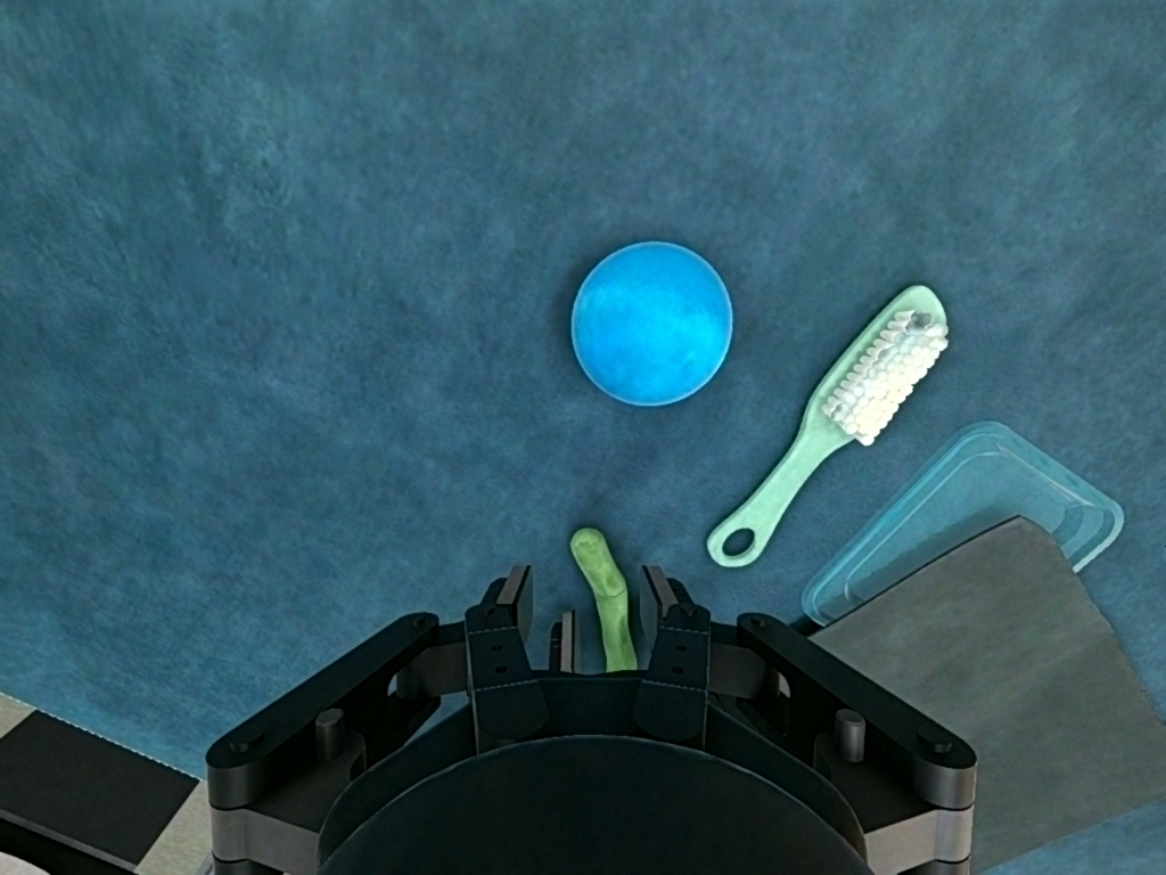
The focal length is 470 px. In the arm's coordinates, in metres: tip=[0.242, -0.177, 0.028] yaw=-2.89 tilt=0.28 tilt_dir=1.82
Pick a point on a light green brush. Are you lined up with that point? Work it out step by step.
Light green brush: at (909, 336)
Spot straight below the gripper: (585, 496)
Offset right in the image ≈ 0.139 m
Offset up in the image ≈ 0.086 m
Image right, in the arm's axes = (cos(yaw), sin(yaw)) = (cos(-2.89), sin(-2.89)) = (-0.969, -0.249)
Image up, in the arm's axes = (-sin(yaw), cos(yaw)) = (0.249, -0.969)
Move = offset right × image right + offset up × image up = 0.139 × (-0.969, -0.249) + 0.086 × (0.249, -0.969) = (-0.113, -0.118) m
Goal = tip + move = (0.242, -0.177) + (-0.113, -0.118) = (0.129, -0.295) m
Distance to move = √((-0.113)² + (-0.118)²) = 0.163 m
Lined up (within 0.02 m)? 0.163 ≥ 0.02, so no
